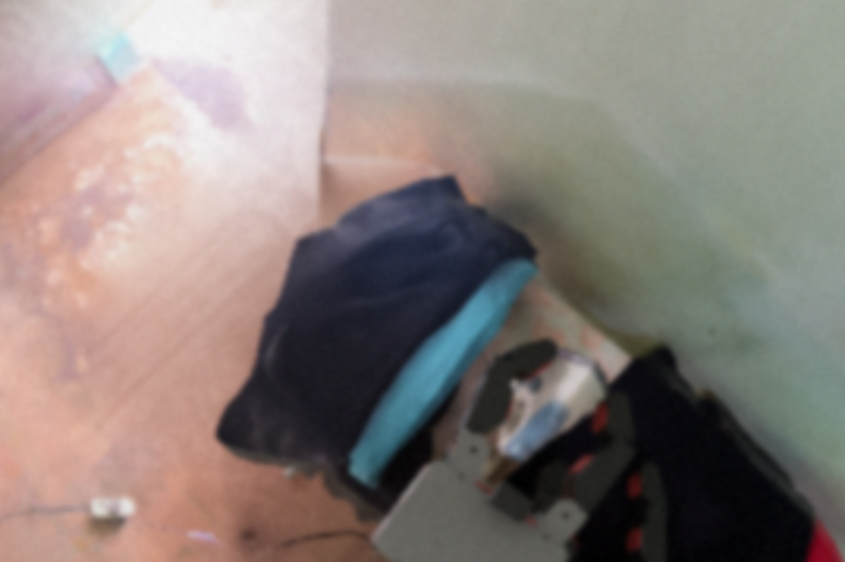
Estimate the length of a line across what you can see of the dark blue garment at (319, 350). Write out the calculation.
True size ≈ 54.2 cm
Endpoints: (226, 448), (465, 198)
Size in the image = √((465 - 226)² + (448 - 198)²) = 346 px
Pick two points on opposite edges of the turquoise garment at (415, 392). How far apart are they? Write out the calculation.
True size ≈ 38.4 cm
Endpoints: (351, 473), (524, 257)
Size in the image = √((524 - 351)² + (473 - 257)²) = 277 px
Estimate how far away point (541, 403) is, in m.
0.739
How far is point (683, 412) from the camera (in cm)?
94.1
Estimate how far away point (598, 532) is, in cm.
86.6
